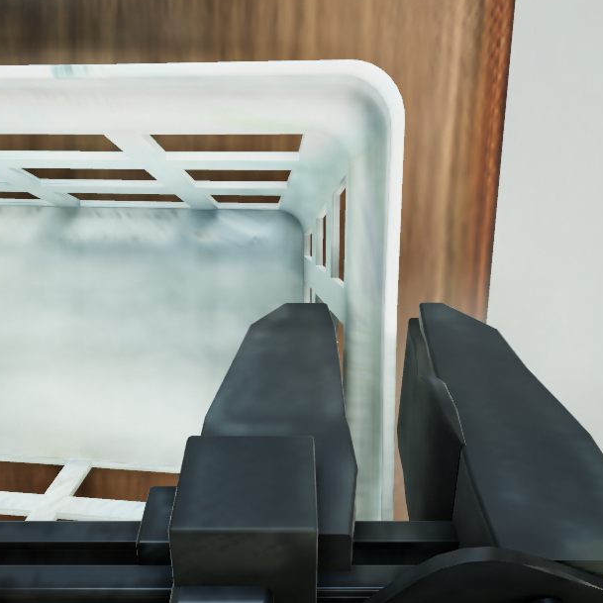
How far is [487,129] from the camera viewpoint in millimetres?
155

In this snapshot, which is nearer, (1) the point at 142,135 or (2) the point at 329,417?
(2) the point at 329,417

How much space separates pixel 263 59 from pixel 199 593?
0.119m

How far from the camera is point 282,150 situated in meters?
0.161

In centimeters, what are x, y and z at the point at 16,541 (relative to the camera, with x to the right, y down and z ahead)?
(-3.0, 2.5, 7.9)

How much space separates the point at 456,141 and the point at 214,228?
0.054m

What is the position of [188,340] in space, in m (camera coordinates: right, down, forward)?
(-0.025, 0.009, 0.168)

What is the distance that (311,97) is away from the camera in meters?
0.103

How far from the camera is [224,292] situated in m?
0.166

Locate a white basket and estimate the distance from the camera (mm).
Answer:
(55, 343), 173 mm

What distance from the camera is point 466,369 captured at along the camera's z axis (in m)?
0.093

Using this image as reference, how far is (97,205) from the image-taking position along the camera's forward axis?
0.166 meters

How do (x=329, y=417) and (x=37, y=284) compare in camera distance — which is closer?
(x=329, y=417)

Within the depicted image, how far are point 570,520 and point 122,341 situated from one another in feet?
0.397

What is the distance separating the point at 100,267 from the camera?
0.553 feet

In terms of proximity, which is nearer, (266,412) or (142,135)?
(266,412)

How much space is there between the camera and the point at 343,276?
0.538 ft

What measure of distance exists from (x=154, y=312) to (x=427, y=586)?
0.378 ft
